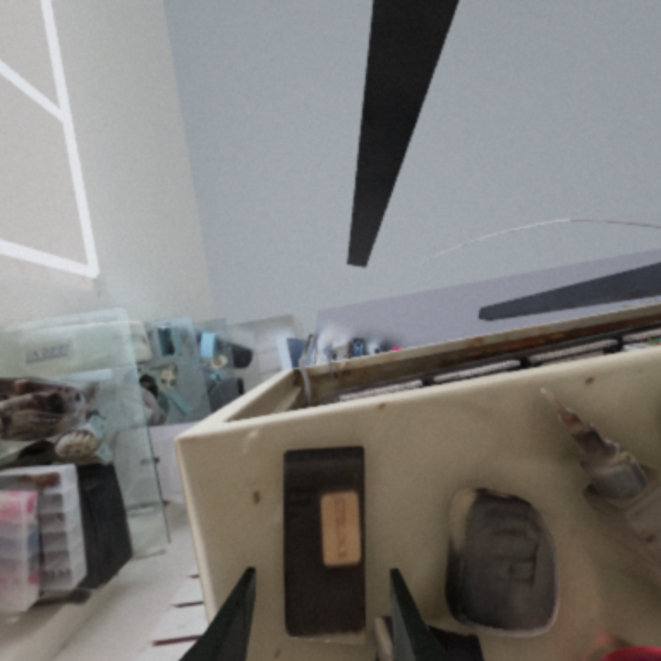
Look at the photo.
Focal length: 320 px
(1) Find the real distance, not the image one, between the clear parts box at 7,521 and the black rectangular block at 318,576. In cm, please. No need to be exact. Answer in a sentence.
Solution: The black rectangular block at 318,576 lies at a distance from the clear parts box at 7,521 of about 75 centimetres.
(2) What's the camera depth reading for the dark grey plastic cover at 510,579 (cm)? No need to be exact. Answer in a sentence.
Solution: Along the camera's viewing axis, the dark grey plastic cover at 510,579 is 11 centimetres out.
(3) distance from camera to pixel 385,618 (cm)? No need to be exact. Answer in a sentence.
Solution: The scene depth at pixel 385,618 is 12 centimetres.
(4) Please compute the straight-line distance between pixel 363,576 and the dark grey plastic cover at 510,579. In cm, please. No need to be exact. Answer in a sentence.
Solution: As the crow flies, pixel 363,576 to the dark grey plastic cover at 510,579 is 6 centimetres.
(5) how far apart pixel 455,524 and pixel 509,340
In cm, please. No need to be exact. Answer in a sentence.
Solution: Measured point to point, pixel 455,524 and pixel 509,340 are 32 centimetres apart.
